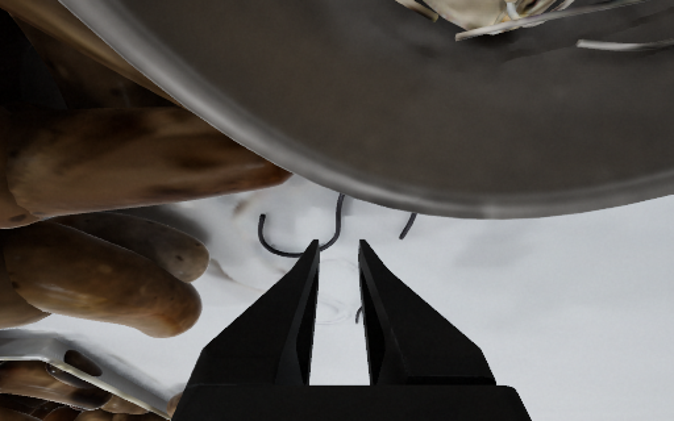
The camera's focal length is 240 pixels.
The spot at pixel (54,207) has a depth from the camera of 7.0 cm.
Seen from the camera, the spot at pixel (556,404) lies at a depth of 42.7 cm.
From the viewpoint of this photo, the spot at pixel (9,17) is 6.6 cm away.
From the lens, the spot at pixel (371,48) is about 8.0 cm away.
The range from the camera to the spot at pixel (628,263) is 17.3 cm.
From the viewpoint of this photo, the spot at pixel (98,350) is 27.8 cm away.
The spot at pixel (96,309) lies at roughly 10.2 cm from the camera.
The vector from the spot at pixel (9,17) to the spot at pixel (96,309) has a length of 10.4 cm.
